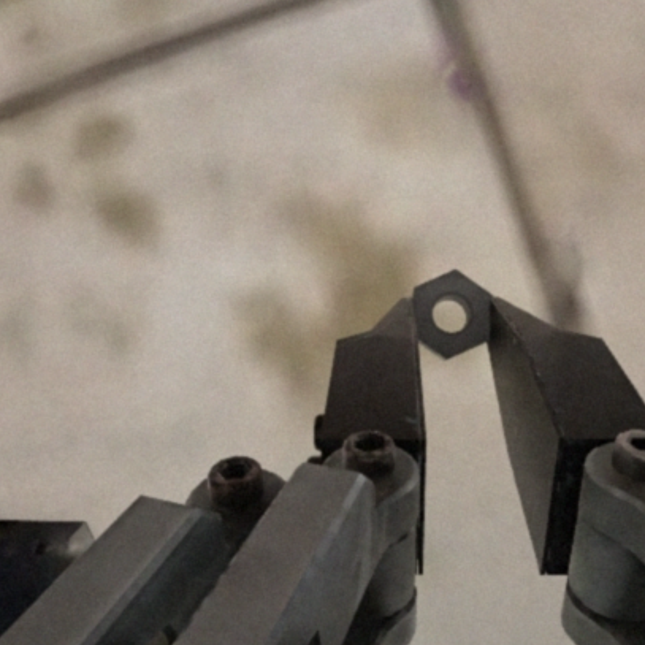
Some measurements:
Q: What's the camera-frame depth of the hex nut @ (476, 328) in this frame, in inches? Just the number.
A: 4.8
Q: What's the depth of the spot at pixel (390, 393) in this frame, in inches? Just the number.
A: 3.2
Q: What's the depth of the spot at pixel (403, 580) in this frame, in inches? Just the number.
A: 2.7
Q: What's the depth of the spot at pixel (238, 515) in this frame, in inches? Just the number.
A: 2.4
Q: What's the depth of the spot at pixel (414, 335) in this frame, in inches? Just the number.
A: 3.9
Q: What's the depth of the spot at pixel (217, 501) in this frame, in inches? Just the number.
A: 2.4
